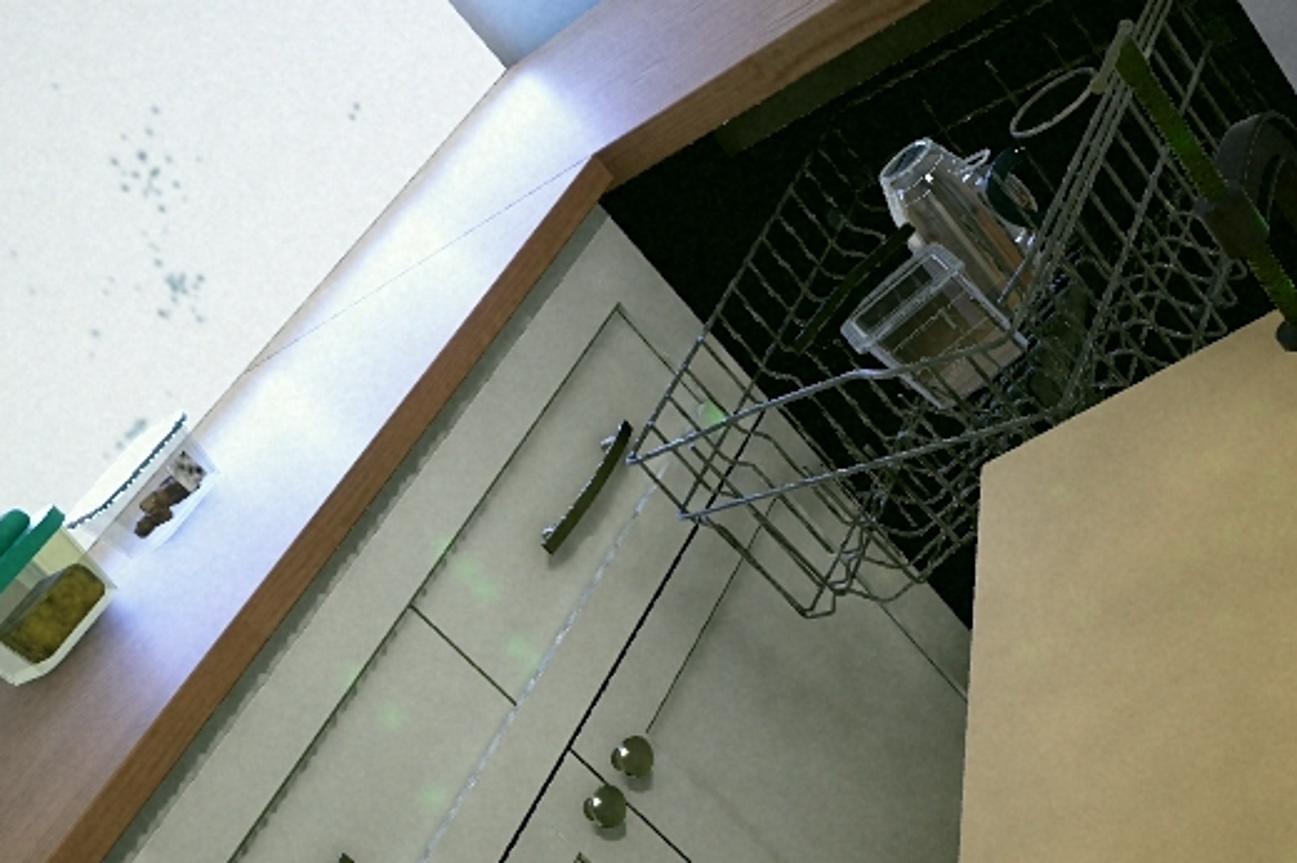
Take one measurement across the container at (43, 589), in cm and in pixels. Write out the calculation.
Physical span ≈ 7.4 cm
Edge pixels: (7, 587), (68, 650)
Apparent span = sqrt((68 - 7)^2 + (650 - 587)^2) = 88 px
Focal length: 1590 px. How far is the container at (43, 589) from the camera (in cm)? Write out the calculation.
Distance from the camera = focal length * physical span / apparent span = 1590 * 7.4 / 88 = 133.7 cm
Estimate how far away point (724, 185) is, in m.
1.351
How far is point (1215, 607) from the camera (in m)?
0.617
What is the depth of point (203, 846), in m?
1.032
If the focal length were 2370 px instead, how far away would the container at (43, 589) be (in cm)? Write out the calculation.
Distance from the camera = focal length * physical span / apparent span = 2370 * 7.4 / 88 = 199.3 cm
